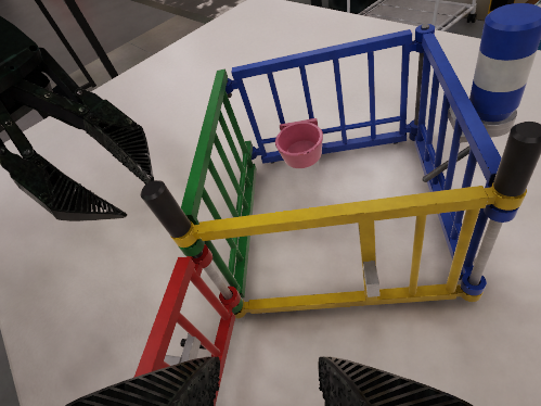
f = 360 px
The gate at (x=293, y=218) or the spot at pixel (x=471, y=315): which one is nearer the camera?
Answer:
the gate at (x=293, y=218)
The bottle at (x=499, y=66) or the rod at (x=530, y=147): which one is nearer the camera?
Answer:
the rod
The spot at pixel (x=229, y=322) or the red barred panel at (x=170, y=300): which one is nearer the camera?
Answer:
the red barred panel at (x=170, y=300)
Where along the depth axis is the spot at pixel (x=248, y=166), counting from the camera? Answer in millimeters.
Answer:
roughly 372 mm
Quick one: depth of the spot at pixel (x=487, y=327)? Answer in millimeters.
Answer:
roughly 238 mm
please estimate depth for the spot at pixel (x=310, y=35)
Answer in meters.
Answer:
roughly 0.555 m
